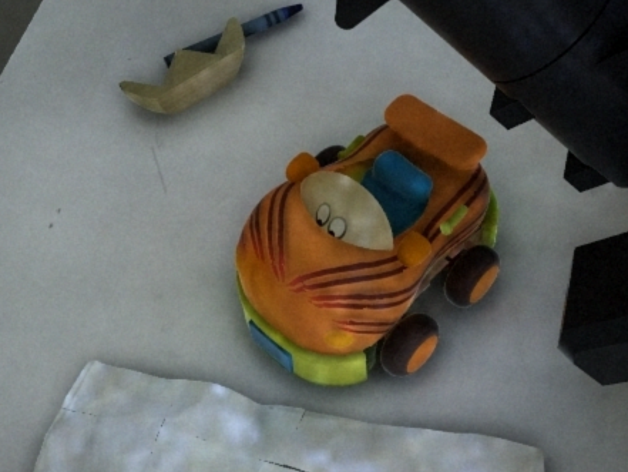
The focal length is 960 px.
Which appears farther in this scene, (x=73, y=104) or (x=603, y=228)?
(x=73, y=104)

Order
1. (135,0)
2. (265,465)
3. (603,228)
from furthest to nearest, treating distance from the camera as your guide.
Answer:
(135,0)
(603,228)
(265,465)

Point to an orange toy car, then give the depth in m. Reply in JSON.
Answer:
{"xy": [355, 268], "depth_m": 0.374}

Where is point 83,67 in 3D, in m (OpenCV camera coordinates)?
(-0.130, -0.094, 0.529)

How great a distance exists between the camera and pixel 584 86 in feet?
1.015

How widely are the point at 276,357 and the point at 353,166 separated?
8.8 centimetres

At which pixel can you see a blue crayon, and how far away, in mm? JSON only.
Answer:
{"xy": [264, 20], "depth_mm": 527}

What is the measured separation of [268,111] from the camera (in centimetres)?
49.9

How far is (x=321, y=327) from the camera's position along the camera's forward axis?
1.237 ft

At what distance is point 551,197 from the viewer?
454mm

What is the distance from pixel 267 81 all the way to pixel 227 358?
0.539 ft

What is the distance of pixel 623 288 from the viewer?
1.011 ft

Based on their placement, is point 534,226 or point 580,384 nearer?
point 580,384

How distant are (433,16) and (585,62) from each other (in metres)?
0.050

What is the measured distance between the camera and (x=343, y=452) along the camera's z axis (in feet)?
1.258

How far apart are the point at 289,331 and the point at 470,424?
8.3cm

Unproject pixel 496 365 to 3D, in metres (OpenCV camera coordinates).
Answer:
(0.077, 0.054, 0.409)

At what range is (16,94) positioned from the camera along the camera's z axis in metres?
0.522

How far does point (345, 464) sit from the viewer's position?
38.0 cm
